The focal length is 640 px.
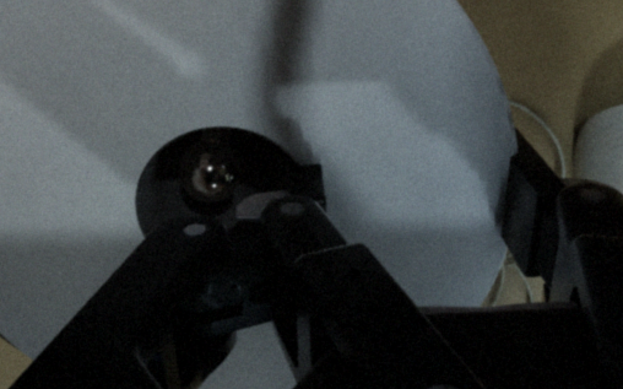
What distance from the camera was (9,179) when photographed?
14.3 cm

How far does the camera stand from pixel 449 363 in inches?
3.16

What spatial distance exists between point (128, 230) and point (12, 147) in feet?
0.104

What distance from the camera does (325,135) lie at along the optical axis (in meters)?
0.144

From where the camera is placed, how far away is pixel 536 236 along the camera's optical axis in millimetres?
138

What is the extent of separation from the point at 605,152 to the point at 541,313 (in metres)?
0.423

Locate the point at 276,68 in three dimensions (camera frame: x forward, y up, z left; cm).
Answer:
(13.6, 2.7, 0.8)

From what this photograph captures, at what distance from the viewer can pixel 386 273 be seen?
3.82 inches

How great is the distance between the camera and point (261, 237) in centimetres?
12.5

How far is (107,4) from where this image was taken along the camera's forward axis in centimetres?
12.7

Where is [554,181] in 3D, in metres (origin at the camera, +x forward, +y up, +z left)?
(0.138, 0.003, -0.051)

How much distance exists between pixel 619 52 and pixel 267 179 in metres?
0.379

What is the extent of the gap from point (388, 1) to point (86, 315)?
0.084m

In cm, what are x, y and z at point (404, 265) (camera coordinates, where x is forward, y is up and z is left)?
(16.1, -1.7, -2.3)

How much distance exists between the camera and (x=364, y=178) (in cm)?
15.0

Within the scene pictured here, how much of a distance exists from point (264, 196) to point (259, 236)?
0.016m

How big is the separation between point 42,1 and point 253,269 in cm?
6.8

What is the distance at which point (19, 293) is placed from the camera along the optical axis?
15.7 centimetres
